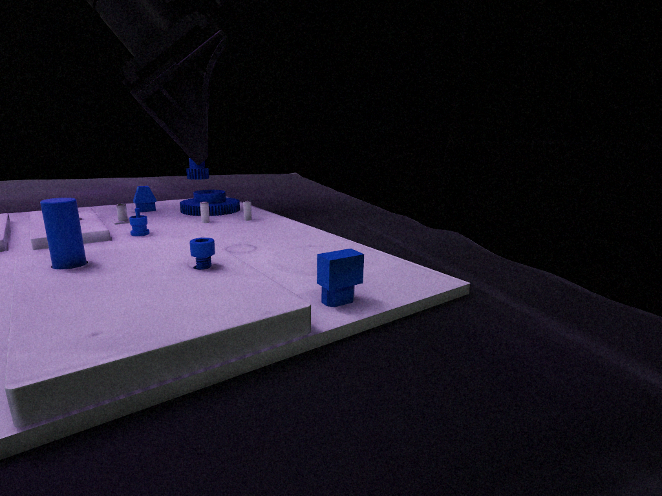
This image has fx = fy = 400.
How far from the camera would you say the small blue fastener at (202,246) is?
212mm.
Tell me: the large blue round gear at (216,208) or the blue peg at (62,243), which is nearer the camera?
The blue peg.
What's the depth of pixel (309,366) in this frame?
165mm.
